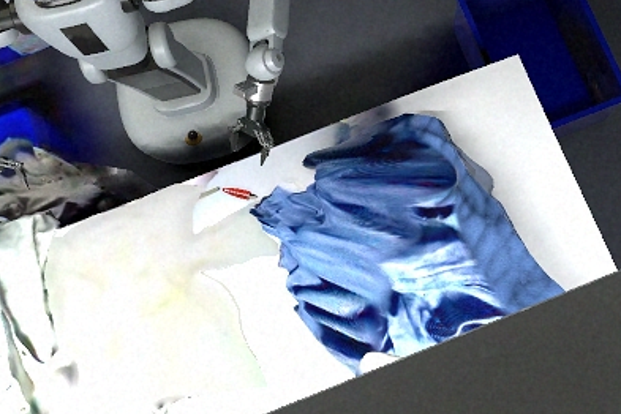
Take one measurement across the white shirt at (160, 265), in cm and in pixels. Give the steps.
Real size ≈ 58.7 cm
Edge pixels: (151, 192), (178, 394)
Size in the image = √((178 - 151)² + (394 - 192)²) = 204 px
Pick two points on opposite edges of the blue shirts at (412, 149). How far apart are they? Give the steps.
Real size ≈ 24.5 cm
Edge pixels: (404, 194), (420, 115)
Size in the image = √((420 - 404)² + (194 - 115)²) = 81 px
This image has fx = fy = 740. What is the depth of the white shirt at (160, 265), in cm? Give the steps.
Distance = focal length · real size / size in the image = 740 · 58.7 / 204 = 212.9 cm
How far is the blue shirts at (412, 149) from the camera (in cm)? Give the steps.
Distance = focal length · real size / size in the image = 740 · 24.5 / 81 = 223.8 cm
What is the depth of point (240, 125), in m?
2.05
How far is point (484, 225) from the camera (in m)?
2.06
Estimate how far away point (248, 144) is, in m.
3.15
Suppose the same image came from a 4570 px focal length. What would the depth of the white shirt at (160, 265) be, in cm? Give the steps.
Distance = focal length · real size / size in the image = 4570 · 58.7 / 204 = 1315.0 cm
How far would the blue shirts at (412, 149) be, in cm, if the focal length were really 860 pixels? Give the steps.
Distance = focal length · real size / size in the image = 860 · 24.5 / 81 = 260.1 cm
